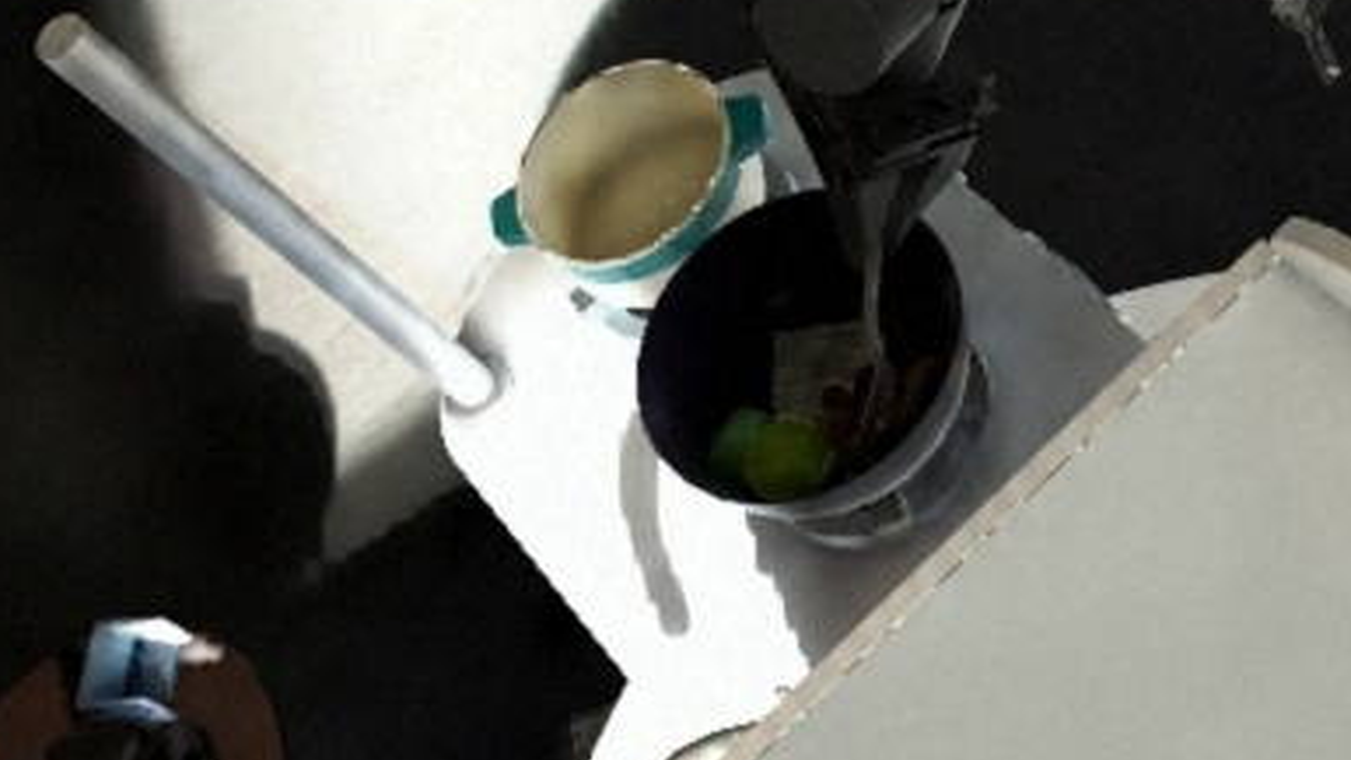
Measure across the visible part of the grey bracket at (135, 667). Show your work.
Actual size ~ 8.4 cm
Opposite edges: (87, 657), (171, 675)
Size in pixels = sqrt((171 - 87)**2 + (675 - 657)**2) = 86 px
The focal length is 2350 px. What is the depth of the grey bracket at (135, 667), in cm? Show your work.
Depth = focal length * actual size / size in pixels = 2350 * 8.4 / 86 = 229.5 cm
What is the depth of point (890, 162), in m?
1.010
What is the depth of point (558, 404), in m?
1.284
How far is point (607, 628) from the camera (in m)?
1.206
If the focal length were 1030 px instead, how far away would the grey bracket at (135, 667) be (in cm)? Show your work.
Depth = focal length * actual size / size in pixels = 1030 * 8.4 / 86 = 100.6 cm
